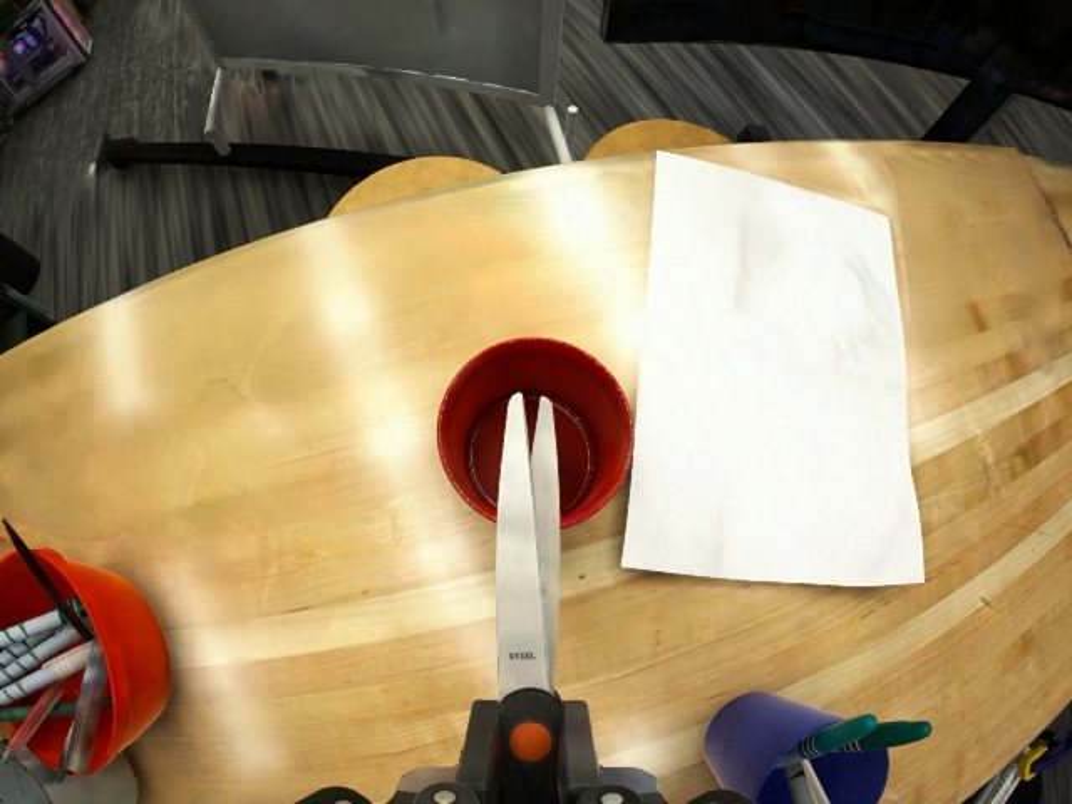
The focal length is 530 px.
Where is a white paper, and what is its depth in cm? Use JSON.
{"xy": [771, 406], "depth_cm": 31.4}
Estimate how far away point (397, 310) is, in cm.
32.2
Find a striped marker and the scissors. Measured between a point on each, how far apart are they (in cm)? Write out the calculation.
Striped marker: pixel (46, 652), depth ≈ 20.4 cm
Scissors: pixel (536, 486), depth ≈ 15.0 cm
Gap across the image ≈ 33.9 cm
Depth gap = 20.4 - 15.0 = 5.4 cm
Total distance = sqrt(gap across the image^2 + depth gap^2) = sqrt(33.9^2 + 5.4^2) = 34.3 cm
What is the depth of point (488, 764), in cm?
9.2
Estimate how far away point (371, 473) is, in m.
0.298
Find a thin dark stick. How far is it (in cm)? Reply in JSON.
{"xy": [19, 546], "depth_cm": 18.5}
